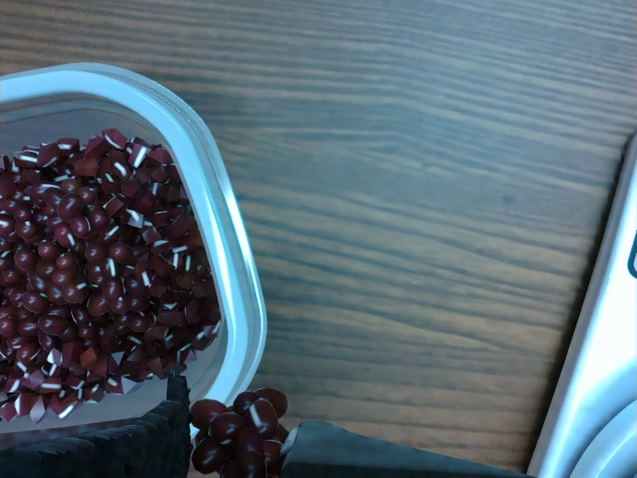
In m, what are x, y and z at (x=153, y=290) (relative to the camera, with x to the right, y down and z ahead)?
(-0.055, 0.017, 0.196)

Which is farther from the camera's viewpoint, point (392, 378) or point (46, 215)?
point (392, 378)

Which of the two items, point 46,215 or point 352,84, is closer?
point 46,215

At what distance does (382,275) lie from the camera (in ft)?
0.793

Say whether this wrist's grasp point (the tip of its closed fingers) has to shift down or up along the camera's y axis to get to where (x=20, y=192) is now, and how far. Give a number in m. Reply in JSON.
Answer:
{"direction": "up", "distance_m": 0.058}

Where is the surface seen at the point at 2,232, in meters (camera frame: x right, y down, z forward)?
(-0.105, -0.002, 0.196)

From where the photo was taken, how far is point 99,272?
195 mm

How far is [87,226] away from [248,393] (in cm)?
10.1

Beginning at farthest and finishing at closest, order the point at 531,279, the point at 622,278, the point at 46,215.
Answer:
the point at 531,279 → the point at 622,278 → the point at 46,215

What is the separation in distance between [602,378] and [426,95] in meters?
0.127

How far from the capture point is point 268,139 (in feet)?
0.775

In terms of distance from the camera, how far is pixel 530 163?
23.7 centimetres

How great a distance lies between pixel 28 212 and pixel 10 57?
0.079 metres

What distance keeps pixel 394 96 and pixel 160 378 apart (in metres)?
0.138

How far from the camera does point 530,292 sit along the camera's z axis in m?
0.242

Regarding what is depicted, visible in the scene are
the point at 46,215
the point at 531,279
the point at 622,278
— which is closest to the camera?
the point at 46,215

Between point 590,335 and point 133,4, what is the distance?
217mm

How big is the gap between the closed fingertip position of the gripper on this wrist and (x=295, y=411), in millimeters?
134

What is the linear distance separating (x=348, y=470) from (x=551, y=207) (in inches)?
8.53

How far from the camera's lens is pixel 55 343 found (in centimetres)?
20.1

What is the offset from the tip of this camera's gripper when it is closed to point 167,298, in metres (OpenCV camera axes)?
(-0.036, -0.022, 0.083)

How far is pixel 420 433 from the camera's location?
24.9 centimetres

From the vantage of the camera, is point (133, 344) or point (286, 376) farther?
point (286, 376)

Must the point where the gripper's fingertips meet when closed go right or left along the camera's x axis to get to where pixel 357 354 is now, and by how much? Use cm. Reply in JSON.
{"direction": "right", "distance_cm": 3.1}

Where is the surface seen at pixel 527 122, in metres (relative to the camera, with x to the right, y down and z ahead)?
(0.084, -0.047, 0.235)

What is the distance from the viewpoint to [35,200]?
7.66 inches

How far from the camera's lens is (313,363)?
9.67 inches
